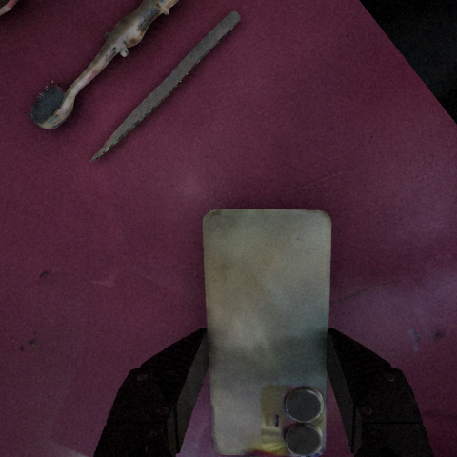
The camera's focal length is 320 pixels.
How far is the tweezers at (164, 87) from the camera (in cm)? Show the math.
True span ≈ 13.5 cm
Edge pixels: (96, 159), (237, 13)
Span in pixels = √((237 - 96)² + (159 - 13)²) = 203 px
Distance from the camera = focal length · true span / span in pixels = 320 · 13.5 / 203 = 21.3 cm
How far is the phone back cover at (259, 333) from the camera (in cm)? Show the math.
True span ≈ 7.5 cm
Edge pixels: (206, 333), (327, 333)
Span in pixels = 327 - 206 = 121 px
Distance from the camera = focal length · true span / span in pixels = 320 · 7.5 / 121 = 19.8 cm
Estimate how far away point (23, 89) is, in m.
0.212
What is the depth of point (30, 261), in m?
0.233
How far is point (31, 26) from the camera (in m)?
0.206
